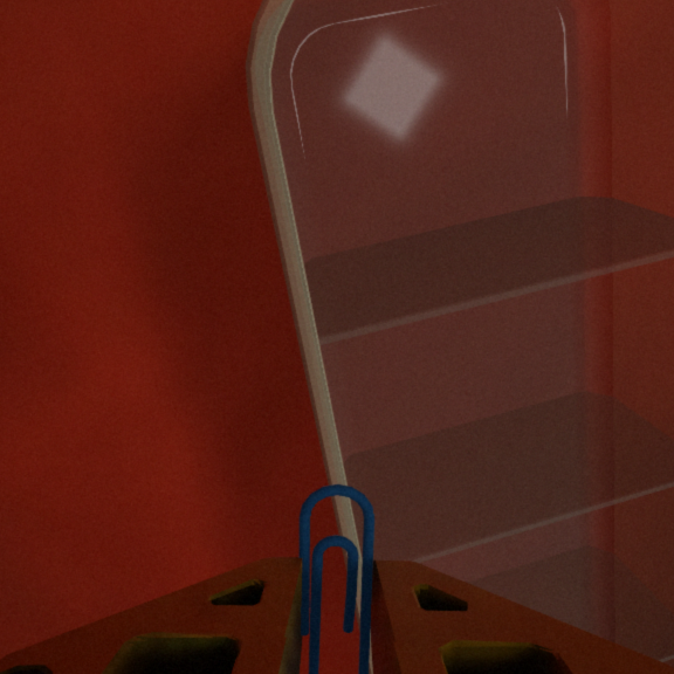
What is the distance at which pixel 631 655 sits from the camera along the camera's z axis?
0.067m

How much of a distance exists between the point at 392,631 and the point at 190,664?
0.020 m

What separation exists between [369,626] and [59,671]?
0.041m

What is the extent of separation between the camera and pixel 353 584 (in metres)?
0.090

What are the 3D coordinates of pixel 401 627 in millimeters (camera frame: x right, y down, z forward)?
(6, 29, 72)

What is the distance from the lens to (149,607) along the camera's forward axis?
7.5 centimetres

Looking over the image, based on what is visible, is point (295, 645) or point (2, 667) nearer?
point (2, 667)

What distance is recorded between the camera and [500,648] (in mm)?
69

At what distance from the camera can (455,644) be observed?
2.73 inches

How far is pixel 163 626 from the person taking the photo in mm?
71

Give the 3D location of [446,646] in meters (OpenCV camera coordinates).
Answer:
(0.010, 0.030, 0.069)

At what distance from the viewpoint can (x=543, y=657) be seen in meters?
0.069

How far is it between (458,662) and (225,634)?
23mm

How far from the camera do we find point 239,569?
0.278 feet

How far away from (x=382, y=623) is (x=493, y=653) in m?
0.015

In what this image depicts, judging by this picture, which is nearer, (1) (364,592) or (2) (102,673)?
(2) (102,673)

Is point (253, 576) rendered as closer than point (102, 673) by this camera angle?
No
